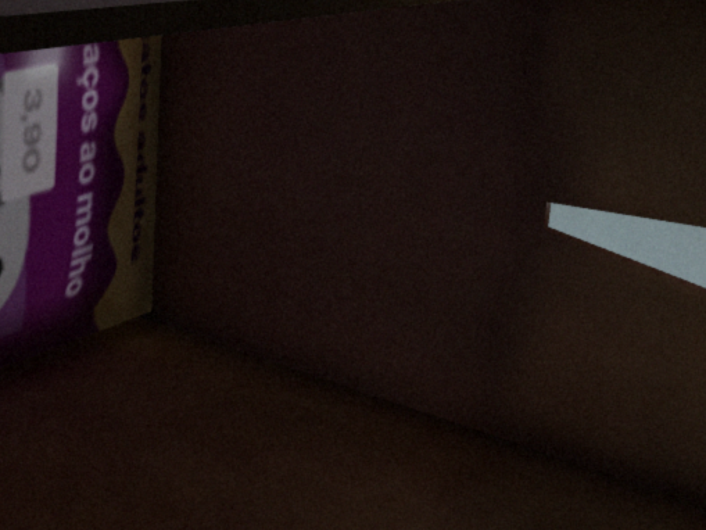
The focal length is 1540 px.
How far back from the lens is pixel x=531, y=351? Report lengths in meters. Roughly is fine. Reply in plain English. From the viewpoint of this photo, pixel x=531, y=351 is 0.29 meters away.
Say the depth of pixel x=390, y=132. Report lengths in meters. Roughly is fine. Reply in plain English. Pixel x=390, y=132 sits 0.29 meters from the camera.
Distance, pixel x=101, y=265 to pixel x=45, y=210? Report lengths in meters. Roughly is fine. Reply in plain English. From pixel x=101, y=265 to pixel x=45, y=210 it is 0.03 meters.
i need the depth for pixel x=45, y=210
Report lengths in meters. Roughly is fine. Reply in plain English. The camera sees pixel x=45, y=210 at a depth of 0.29 meters.
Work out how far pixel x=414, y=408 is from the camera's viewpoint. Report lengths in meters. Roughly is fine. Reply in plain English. The camera is separated from pixel x=414, y=408 by 0.30 meters.
